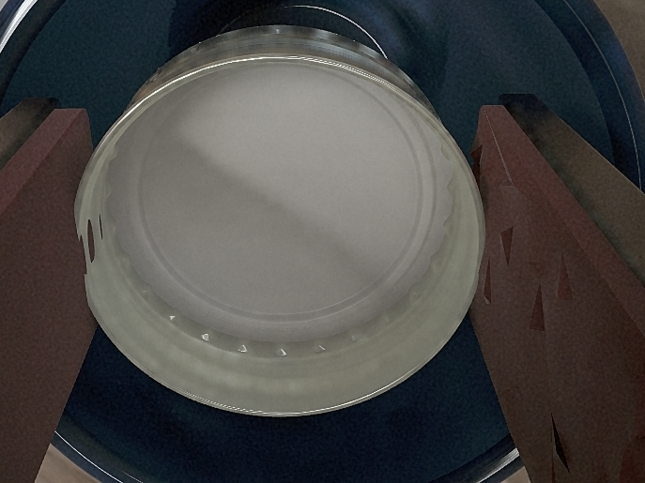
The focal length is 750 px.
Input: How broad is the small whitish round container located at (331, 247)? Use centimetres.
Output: 3.9
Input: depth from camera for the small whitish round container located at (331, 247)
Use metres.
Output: 0.085
